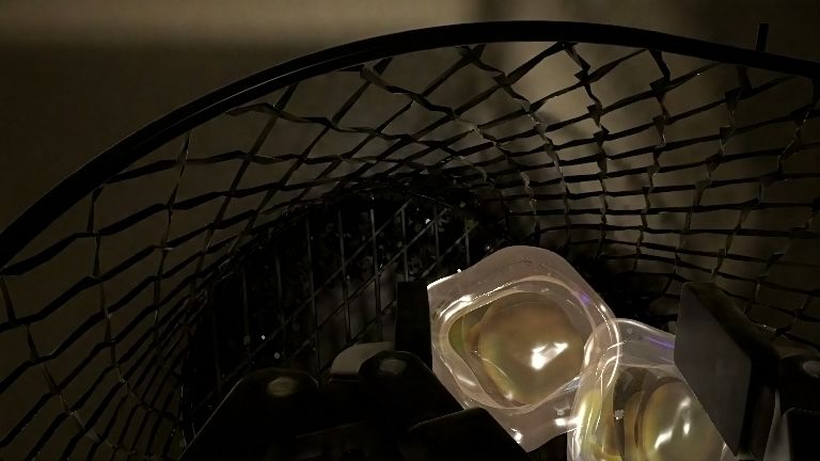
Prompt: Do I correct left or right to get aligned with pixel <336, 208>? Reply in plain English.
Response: Hmm, left.

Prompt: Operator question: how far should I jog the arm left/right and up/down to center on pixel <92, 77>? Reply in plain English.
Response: Just 11.4 cm to the left and 5.4 cm up.

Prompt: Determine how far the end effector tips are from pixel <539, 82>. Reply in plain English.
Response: About 6.6 cm.

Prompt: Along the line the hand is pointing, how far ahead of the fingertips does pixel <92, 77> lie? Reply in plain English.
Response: About 2.1 cm along the axis.

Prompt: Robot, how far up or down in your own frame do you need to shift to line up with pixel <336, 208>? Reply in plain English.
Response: Roughly 2.1 cm up.

